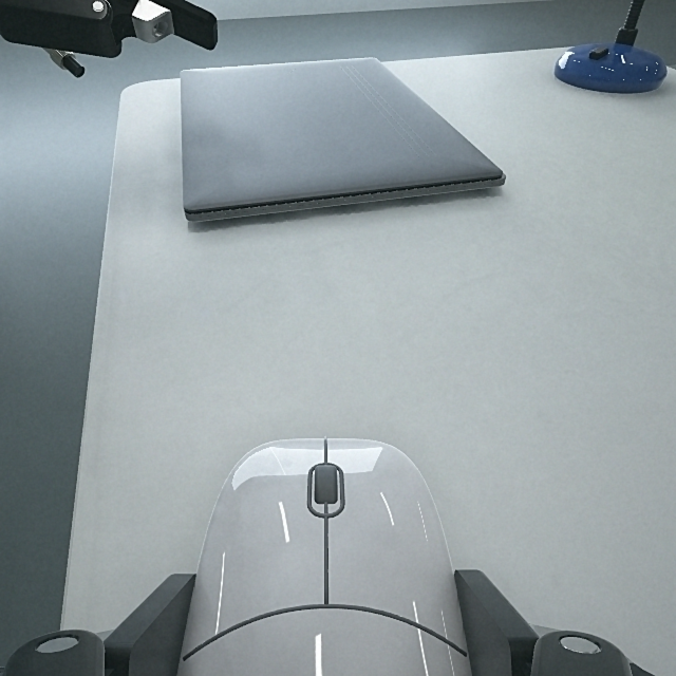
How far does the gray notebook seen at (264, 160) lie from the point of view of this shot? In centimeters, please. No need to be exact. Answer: 34
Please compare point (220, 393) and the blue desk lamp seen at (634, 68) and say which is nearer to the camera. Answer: point (220, 393)
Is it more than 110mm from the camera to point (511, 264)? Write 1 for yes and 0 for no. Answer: 1
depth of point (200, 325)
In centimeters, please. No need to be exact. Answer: 24
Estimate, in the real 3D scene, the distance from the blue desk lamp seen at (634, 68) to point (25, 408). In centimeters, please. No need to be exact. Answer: 130
